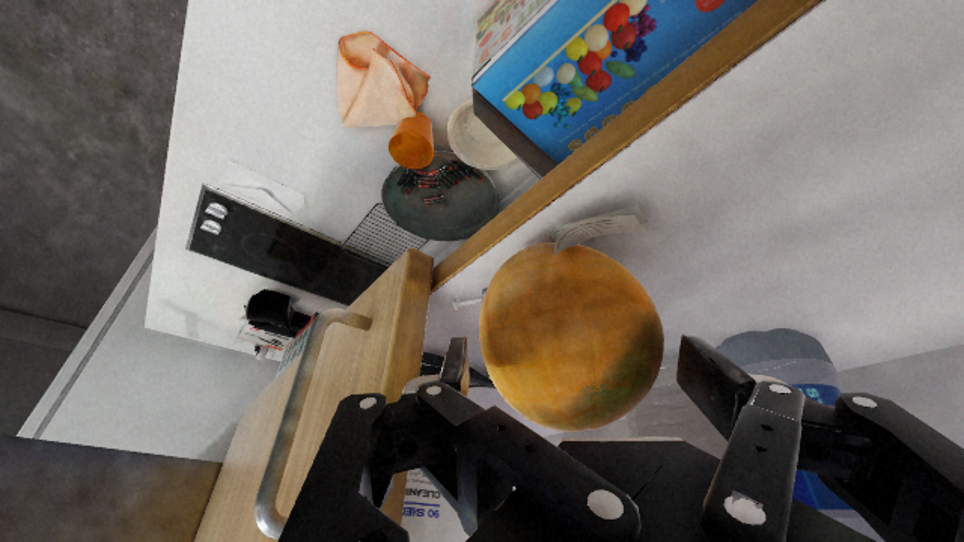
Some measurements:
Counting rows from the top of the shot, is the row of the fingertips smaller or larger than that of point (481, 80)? larger
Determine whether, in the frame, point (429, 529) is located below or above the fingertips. below
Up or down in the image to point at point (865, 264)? up
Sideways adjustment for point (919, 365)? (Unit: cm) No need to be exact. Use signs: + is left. -28
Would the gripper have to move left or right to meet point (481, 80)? left
